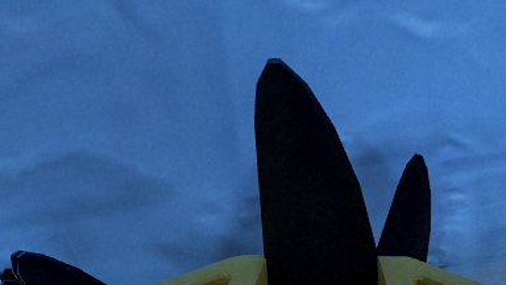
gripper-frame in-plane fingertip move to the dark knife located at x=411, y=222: Right: 0.021 m / down: 0.029 m.
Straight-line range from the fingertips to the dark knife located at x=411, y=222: 0.061 m.
